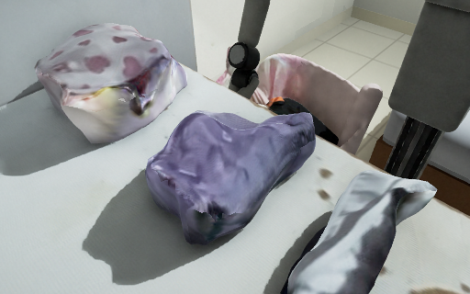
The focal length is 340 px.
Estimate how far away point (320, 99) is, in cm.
127.3
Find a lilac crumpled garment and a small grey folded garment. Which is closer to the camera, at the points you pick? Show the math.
Lilac crumpled garment: at (204, 187), depth ≈ 21.5 cm
Small grey folded garment: at (352, 270), depth ≈ 15.4 cm
Compare the depths: 15.4 < 21.5
Answer: small grey folded garment
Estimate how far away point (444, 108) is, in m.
0.780
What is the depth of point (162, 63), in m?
0.311
